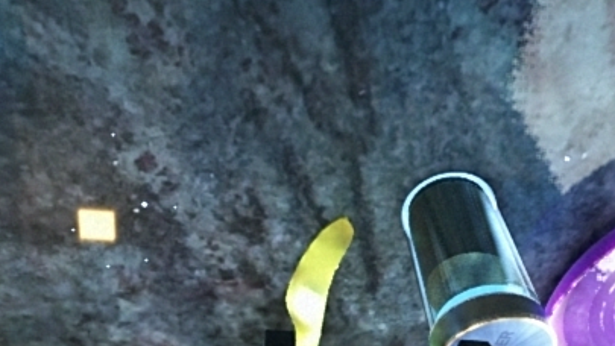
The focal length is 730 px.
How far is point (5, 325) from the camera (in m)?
0.38
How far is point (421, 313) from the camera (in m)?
0.39
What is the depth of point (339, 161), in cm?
32.1
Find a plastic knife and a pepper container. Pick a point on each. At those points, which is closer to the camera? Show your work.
Plastic knife: pixel (330, 240), depth ≈ 34.8 cm
Pepper container: pixel (463, 266), depth ≈ 27.9 cm
Depths: 27.9 < 34.8
Closer: pepper container
